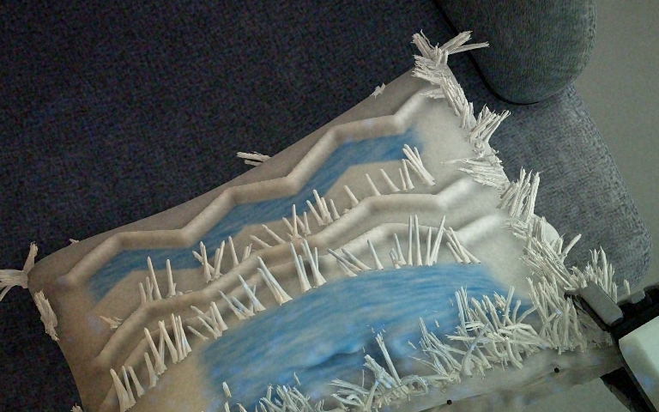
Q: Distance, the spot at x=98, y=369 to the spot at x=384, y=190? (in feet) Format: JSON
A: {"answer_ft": 1}
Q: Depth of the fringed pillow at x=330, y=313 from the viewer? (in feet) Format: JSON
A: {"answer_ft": 5}
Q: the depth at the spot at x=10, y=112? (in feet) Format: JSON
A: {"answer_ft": 6}
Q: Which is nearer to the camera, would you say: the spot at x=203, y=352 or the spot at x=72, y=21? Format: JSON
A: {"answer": "spot at x=203, y=352"}
